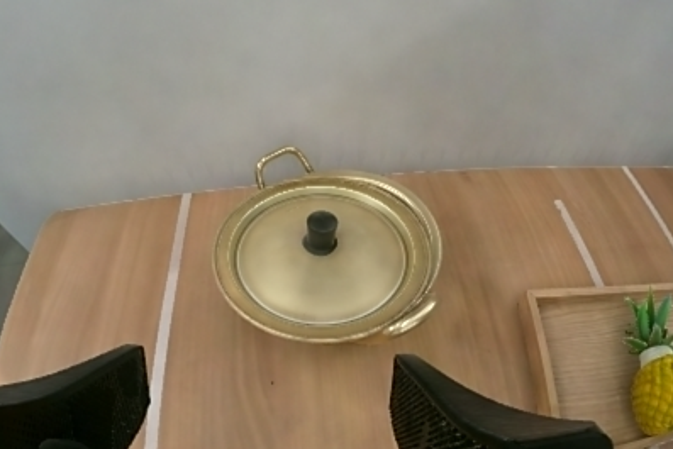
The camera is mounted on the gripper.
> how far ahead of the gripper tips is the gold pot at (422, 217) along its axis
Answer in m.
0.215
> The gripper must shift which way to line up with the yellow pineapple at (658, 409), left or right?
right
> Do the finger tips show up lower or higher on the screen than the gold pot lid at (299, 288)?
Lower
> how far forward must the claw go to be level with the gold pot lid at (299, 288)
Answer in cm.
15.9
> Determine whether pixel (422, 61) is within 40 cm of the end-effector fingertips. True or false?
True
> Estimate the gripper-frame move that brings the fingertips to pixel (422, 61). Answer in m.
right 0.116, up 0.167, forward 0.251
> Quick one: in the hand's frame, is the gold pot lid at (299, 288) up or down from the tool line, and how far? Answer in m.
down 0.020
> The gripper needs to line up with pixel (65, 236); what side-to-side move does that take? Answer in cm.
left 30.1
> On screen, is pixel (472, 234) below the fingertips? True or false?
False
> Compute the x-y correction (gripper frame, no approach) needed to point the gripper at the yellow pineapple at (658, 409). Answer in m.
right 0.285, down 0.098
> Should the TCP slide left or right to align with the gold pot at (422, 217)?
right
